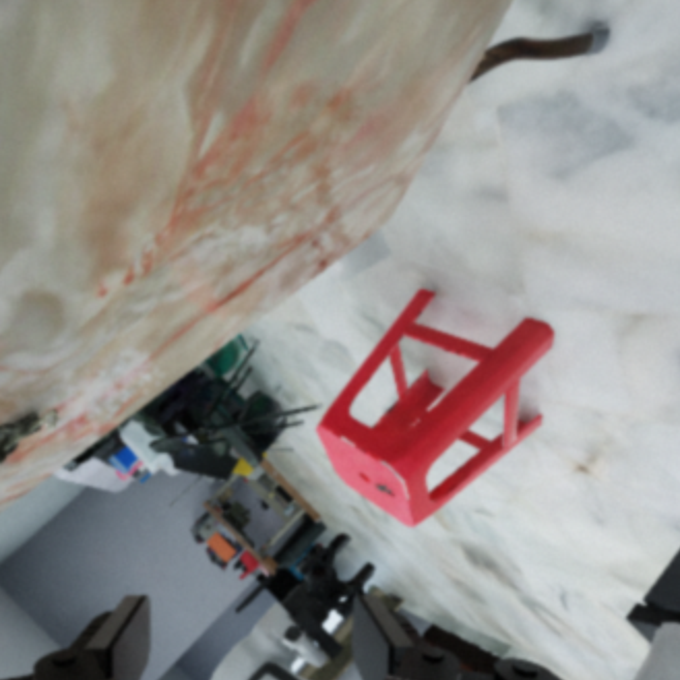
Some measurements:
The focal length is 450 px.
Input: Estimate the true distance between pixel 319,160 and the red plastic stool at 526,340.
Output: 71.3 centimetres
Input: Estimate the true distance between pixel 544,67 and pixel 48,265.
Output: 76.2 centimetres
Input: Estimate the true distance between pixel 348,277 and pixel 439,385.
Output: 42.7 centimetres
Input: Estimate the true distance between pixel 189,65 and pixel 87,112.
Output: 6.2 centimetres
